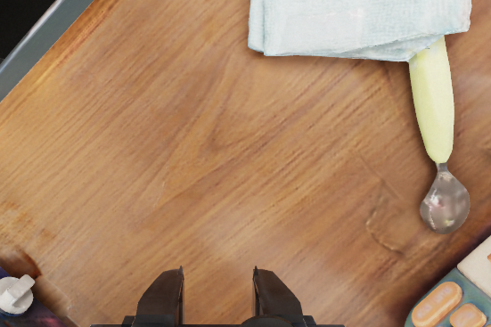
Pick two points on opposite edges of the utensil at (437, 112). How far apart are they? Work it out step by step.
Real size ≈ 12.6 cm
Edge pixels: (432, 43), (446, 234)
Size in the image = √((446 - 432)² + (234 - 43)²) = 192 px
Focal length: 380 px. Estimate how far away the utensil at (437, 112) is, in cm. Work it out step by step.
Depth = focal length · real size / size in the image = 380 · 12.6 / 192 = 24.9 cm
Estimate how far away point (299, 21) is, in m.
0.24
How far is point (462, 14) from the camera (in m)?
0.22
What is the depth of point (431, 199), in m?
0.25
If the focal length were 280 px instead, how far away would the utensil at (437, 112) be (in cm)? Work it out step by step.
Depth = focal length · real size / size in the image = 280 · 12.6 / 192 = 18.4 cm
